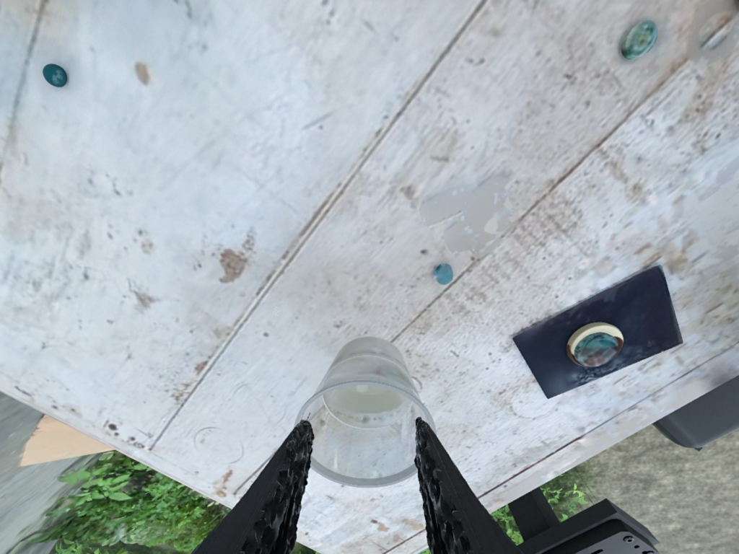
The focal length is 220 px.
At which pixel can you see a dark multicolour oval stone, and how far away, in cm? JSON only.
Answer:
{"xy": [587, 355], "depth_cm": 17.2}

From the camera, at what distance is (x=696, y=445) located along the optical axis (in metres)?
0.434

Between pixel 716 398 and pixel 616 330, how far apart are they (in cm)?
53.0

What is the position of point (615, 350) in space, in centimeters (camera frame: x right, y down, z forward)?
(19.3, 5.8, 17.0)

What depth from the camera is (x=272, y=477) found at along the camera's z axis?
0.063 m

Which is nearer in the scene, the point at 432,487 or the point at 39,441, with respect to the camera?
the point at 432,487

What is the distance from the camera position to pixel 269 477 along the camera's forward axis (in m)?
0.063

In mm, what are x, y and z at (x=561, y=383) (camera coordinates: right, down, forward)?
(172, 95, 194)

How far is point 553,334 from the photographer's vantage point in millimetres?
179

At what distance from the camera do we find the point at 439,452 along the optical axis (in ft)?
0.237

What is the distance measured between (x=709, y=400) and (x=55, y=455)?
4.978 ft

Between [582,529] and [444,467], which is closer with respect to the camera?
[444,467]

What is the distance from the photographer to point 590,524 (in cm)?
24.5

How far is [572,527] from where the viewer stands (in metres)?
0.254

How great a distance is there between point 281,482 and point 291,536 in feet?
0.080

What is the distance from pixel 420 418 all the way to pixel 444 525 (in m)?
0.032

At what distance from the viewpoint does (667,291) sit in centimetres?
16.4

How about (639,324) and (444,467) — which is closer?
(444,467)
